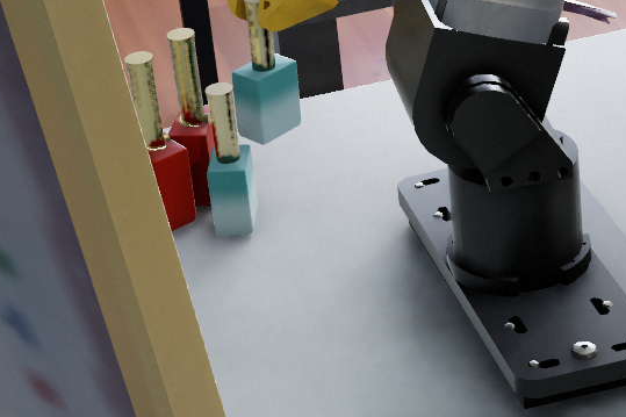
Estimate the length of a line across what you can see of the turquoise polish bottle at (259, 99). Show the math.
Real span: about 3.6 cm
Opposite edges: (234, 102), (299, 96)
Apparent span = sqrt((299 - 234)^2 + (102 - 96)^2) = 65 px
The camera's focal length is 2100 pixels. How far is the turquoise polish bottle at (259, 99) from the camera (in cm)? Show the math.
Distance = focal length * real span / apparent span = 2100 * 3.6 / 65 = 116.3 cm
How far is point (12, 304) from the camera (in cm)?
63.7
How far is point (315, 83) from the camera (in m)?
1.461
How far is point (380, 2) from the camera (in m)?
1.350
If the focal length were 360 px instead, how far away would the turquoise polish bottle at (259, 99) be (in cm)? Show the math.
Distance = focal length * real span / apparent span = 360 * 3.6 / 65 = 19.9 cm
